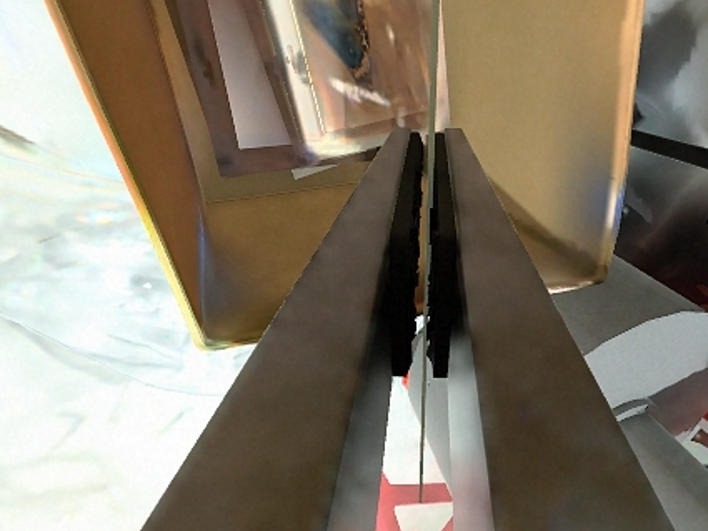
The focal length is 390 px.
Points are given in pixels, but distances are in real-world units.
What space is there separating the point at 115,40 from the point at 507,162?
0.309 metres

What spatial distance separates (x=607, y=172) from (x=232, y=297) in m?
0.292

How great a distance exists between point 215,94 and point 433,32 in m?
0.384

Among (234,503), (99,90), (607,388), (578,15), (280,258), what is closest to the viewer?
(234,503)

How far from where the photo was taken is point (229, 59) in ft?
1.189

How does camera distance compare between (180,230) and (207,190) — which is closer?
(180,230)

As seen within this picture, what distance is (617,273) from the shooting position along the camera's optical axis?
1.709 feet

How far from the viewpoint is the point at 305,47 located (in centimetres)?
35.1

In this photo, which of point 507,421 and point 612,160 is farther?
point 612,160

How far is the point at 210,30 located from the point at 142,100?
0.156 metres

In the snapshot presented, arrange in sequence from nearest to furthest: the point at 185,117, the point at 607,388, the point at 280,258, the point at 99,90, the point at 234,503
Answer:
the point at 234,503 → the point at 99,90 → the point at 280,258 → the point at 185,117 → the point at 607,388

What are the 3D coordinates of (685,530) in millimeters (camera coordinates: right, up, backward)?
(383, -307, -408)

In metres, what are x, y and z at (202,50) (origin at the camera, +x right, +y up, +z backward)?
(-0.131, 0.192, -0.359)

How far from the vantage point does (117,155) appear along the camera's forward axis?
0.184 m

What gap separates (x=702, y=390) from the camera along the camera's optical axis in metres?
0.576

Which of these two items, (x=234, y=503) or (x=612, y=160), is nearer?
(x=234, y=503)

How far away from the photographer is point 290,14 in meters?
0.340

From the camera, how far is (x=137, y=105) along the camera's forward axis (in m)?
0.231

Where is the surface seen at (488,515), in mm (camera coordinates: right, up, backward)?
(7, -12, -19)

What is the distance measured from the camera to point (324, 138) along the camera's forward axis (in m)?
0.401

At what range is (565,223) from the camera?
0.308m

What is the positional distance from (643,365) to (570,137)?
388 mm

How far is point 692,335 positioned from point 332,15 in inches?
23.77
